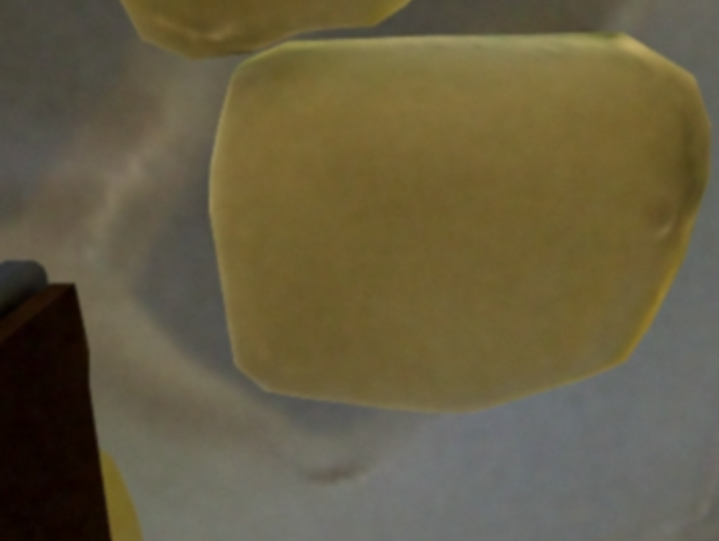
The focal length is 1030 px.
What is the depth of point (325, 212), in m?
0.090
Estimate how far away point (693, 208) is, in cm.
9.5
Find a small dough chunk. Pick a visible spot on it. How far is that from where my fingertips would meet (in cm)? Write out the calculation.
Where the fingertips would meet: pixel (449, 411), depth ≈ 8.9 cm
Small dough chunk: pixel (543, 243), depth ≈ 9.1 cm
Forward = object depth − fingertip depth = 9.1 − 8.9 = 0.2 cm
Right of the fingertips ≈ 0.8 cm
Down from the fingertips ≈ -1.5 cm
Straight-line distance = √(forward² + right² + down²) = √(0.2² + 0.8² + (-1.5)²) = 1.7 cm
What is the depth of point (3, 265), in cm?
8.2
